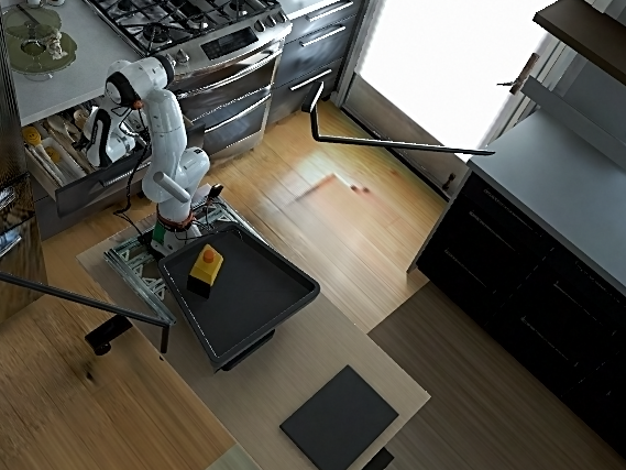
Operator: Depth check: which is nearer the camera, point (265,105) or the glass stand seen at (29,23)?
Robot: the glass stand seen at (29,23)
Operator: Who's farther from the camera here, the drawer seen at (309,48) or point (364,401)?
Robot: the drawer seen at (309,48)
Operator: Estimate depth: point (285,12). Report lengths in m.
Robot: 3.19 m
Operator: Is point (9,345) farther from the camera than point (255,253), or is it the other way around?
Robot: point (9,345)
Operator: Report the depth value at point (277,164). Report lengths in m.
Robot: 3.82 m
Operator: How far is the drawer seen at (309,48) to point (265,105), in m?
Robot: 0.40 m
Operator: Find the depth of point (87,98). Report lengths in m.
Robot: 2.59 m
